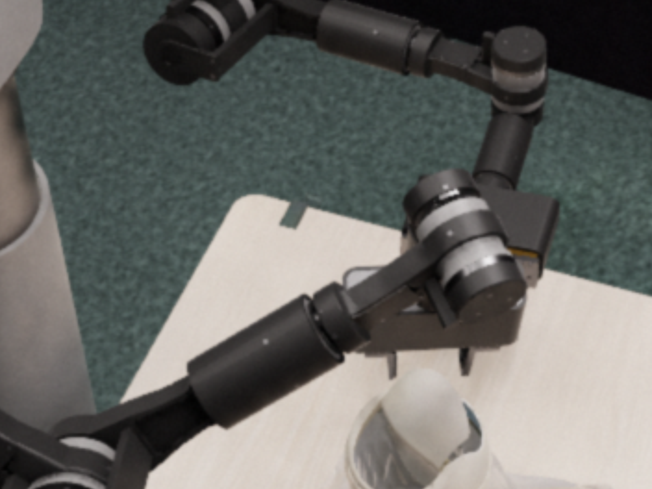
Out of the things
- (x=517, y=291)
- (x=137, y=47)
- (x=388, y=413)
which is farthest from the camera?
(x=137, y=47)

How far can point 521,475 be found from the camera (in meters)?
1.819

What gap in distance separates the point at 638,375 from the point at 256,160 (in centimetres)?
124.2

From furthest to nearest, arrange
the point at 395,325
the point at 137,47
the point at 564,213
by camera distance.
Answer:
1. the point at 137,47
2. the point at 564,213
3. the point at 395,325

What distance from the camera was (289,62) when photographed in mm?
3184

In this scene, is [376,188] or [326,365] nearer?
[326,365]

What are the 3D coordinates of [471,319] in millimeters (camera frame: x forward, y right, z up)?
(1304, 105, -54)

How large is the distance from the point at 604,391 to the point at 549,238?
0.199 m

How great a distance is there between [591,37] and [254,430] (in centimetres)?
140.1

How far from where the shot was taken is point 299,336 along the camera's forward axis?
1.315 metres

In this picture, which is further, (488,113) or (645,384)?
(488,113)

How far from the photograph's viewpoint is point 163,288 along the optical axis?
284.3 centimetres

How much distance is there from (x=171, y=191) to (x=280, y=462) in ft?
3.946

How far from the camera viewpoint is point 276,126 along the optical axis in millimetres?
3077

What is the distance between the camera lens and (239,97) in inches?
123.17

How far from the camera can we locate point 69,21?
327.6 centimetres

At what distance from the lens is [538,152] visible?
3.015m

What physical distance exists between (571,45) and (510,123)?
1.234 metres

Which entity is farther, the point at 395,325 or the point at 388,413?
the point at 388,413

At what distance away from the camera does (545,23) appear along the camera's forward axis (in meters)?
3.072

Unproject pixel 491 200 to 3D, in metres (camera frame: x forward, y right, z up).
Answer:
(1.815, 0.166, 0.044)

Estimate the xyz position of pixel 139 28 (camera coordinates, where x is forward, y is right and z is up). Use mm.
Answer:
(3256, -334, 387)

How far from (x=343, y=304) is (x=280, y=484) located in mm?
545
